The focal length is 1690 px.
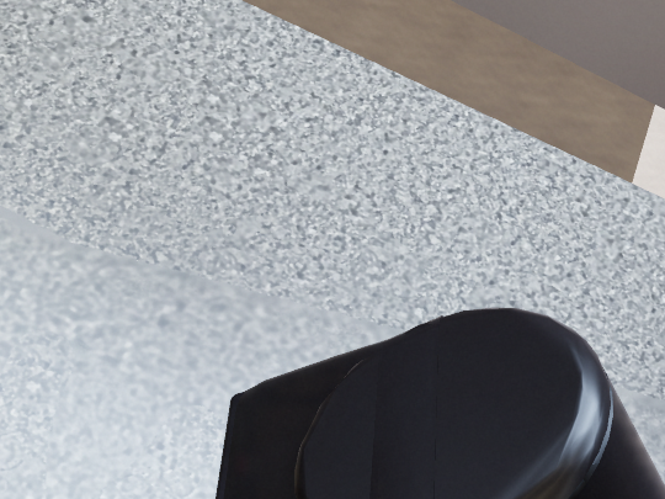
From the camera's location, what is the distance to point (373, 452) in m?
0.379

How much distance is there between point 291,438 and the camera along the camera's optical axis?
1.317ft

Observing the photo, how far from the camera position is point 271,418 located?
16.18 inches

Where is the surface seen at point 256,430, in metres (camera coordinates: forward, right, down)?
(0.411, -0.018, 0.044)

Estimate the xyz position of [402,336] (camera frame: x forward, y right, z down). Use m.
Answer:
(0.404, 0.017, 0.021)

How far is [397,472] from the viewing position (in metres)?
0.370

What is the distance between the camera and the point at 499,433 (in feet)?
1.198

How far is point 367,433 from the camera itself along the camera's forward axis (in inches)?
15.15

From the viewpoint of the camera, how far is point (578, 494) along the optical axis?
35.5 centimetres

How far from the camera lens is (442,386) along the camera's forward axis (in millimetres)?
385

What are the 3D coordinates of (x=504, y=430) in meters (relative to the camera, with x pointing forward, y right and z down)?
(0.365, 0.037, 0.039)

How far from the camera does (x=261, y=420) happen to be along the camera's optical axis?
412mm
